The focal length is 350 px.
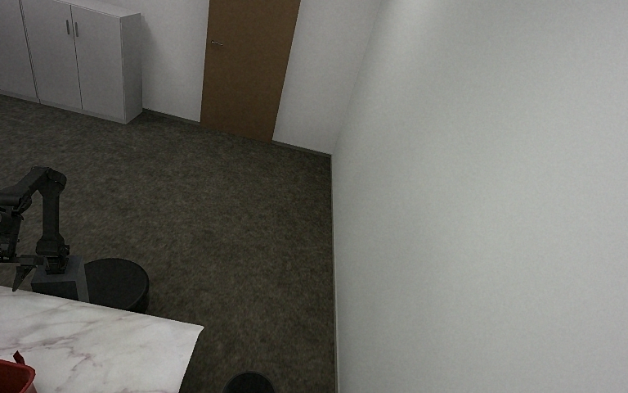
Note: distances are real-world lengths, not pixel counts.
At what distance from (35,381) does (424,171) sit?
153.3cm

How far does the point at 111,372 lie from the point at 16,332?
13.73 inches

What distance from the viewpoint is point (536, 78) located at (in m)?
0.92

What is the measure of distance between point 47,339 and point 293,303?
1.50m

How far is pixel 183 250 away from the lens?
2.56m

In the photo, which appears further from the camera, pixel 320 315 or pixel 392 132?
pixel 320 315

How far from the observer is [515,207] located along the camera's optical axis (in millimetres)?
879

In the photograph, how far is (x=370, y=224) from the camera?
2080 mm

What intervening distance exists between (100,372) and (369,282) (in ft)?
4.09

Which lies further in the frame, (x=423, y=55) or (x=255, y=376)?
(x=423, y=55)

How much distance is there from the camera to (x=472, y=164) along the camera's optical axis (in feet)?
3.69

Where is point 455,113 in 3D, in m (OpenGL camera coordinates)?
(0.542, 0.317, -1.321)

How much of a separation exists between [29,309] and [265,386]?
1039 mm

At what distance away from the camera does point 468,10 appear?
4.670 ft

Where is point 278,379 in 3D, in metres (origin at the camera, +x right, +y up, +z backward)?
(-0.201, -1.035, -1.956)

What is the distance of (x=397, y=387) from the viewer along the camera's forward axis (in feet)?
4.19

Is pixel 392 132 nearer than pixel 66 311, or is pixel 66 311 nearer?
pixel 66 311

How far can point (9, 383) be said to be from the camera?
3.129 feet

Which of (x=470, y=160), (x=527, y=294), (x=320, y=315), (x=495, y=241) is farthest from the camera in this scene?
(x=320, y=315)

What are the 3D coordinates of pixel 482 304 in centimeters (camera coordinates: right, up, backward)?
(44.7, -28.8, -92.0)

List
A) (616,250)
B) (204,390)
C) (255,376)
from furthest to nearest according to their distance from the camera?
(204,390) > (255,376) > (616,250)

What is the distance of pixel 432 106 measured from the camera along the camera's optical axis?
5.101ft

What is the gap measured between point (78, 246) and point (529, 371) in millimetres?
2619
